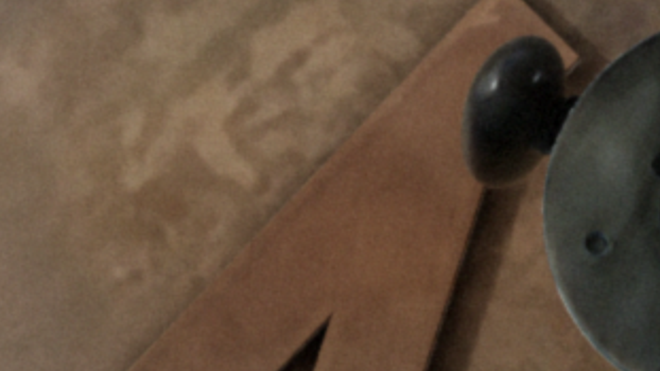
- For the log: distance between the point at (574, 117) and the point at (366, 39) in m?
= 0.29
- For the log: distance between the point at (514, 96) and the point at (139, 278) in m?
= 0.27
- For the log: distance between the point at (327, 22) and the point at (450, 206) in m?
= 0.11
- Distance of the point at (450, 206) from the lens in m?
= 1.63
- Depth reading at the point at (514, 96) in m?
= 1.45
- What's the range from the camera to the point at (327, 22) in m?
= 1.66
